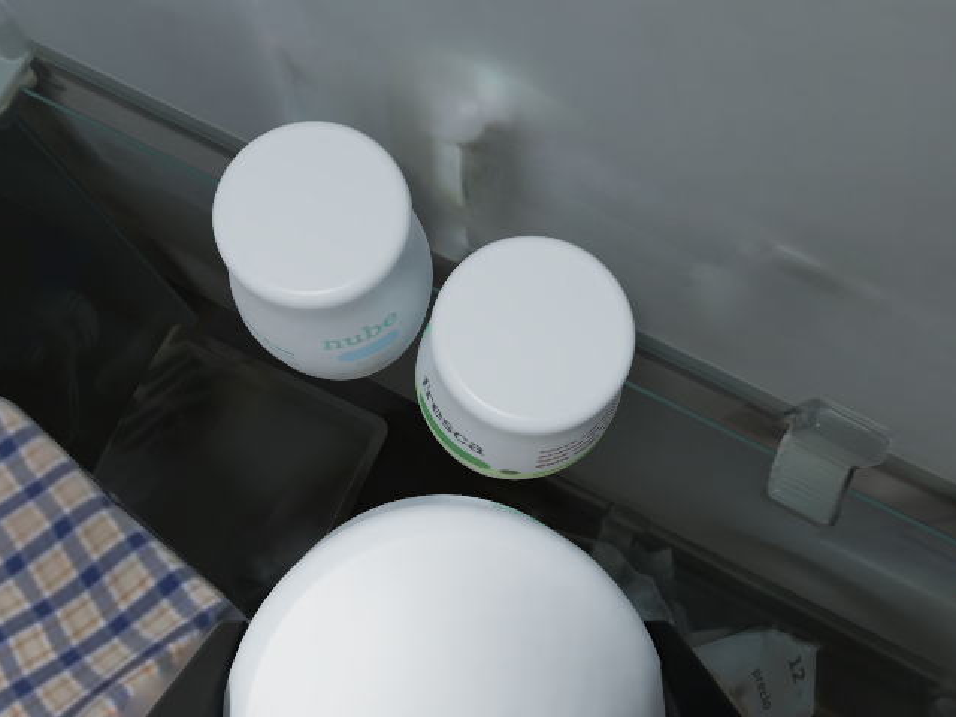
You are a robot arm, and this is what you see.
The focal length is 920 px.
Prompt: fingertips—the white roll-on bottle at pixel (529, 386) distance? (in centimetres) Number only.
Response: 9.9

